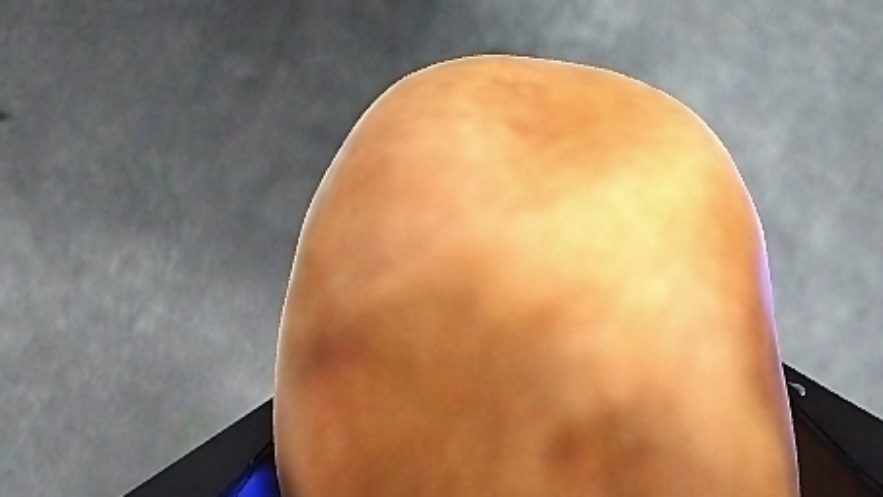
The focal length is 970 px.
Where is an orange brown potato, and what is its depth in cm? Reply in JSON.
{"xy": [614, 468], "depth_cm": 8.5}
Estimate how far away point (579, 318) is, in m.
0.086
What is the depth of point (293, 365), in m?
0.097
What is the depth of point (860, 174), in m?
0.229
